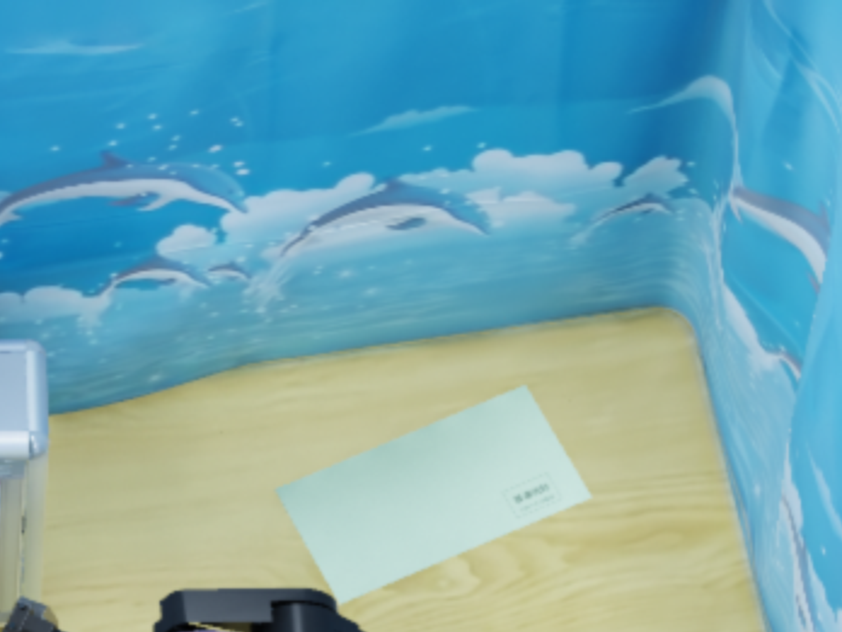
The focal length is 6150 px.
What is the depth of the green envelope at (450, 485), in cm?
488.4
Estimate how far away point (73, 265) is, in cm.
452.3
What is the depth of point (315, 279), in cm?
460.8
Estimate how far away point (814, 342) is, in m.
4.273
